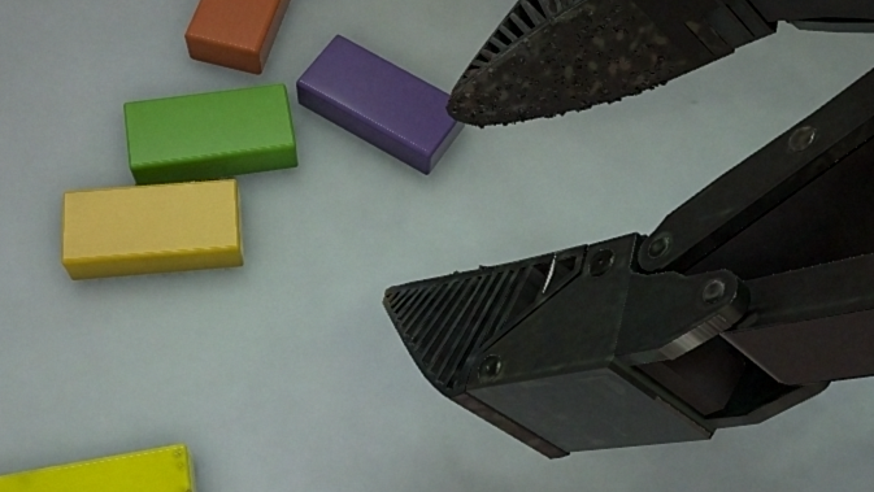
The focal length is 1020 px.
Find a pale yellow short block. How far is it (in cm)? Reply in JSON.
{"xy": [182, 239], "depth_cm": 35.9}
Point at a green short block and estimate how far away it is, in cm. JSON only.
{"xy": [229, 140], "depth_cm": 37.7}
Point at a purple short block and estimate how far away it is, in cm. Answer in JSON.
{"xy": [334, 77], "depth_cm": 39.4}
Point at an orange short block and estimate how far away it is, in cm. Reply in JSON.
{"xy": [244, 8], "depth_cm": 40.4}
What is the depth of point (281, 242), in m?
0.38
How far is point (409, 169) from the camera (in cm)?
39.7
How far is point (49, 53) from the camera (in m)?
0.41
